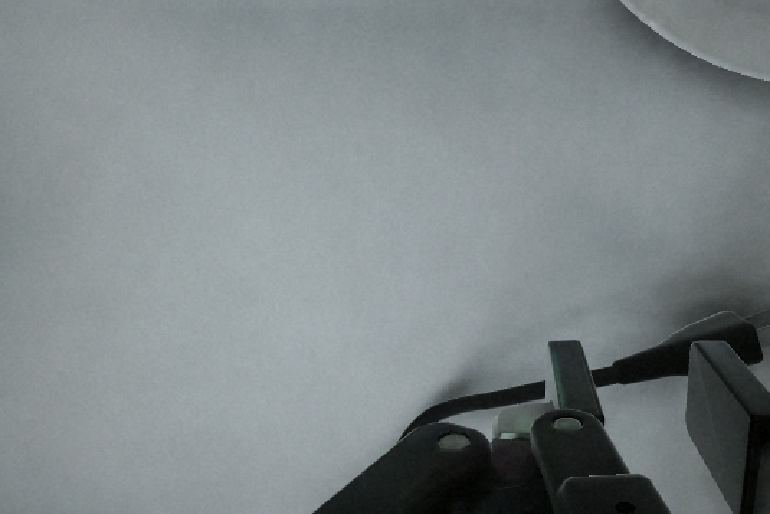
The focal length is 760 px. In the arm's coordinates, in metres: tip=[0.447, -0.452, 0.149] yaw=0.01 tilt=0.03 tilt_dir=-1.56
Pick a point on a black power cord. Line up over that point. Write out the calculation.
Black power cord: pixel (677, 349)
Going straight down, the gripper lands at: (579, 267)
Gap right in the image ≈ 0.027 m
Gap up in the image ≈ -0.018 m
Image right, in the arm's axes = (cos(yaw), sin(yaw)) = (cos(0.01), sin(0.01)) = (1.000, 0.010)
Image up, in the arm's axes = (-sin(yaw), cos(yaw)) = (-0.010, 1.000)
Move = gap right * image right + gap up * image up = 0.027 * (1.000, 0.010) + (-0.018) * (-0.010, 1.000) = (0.027, -0.018) m
Target = tip + move = (0.447, -0.452) + (0.027, -0.018) = (0.474, -0.470) m
Distance to move = sqrt(0.027^2 + (-0.018)^2) = 0.032 m
Lined up to begin with (within 0.02 m)? 0.032 >= 0.02, so no
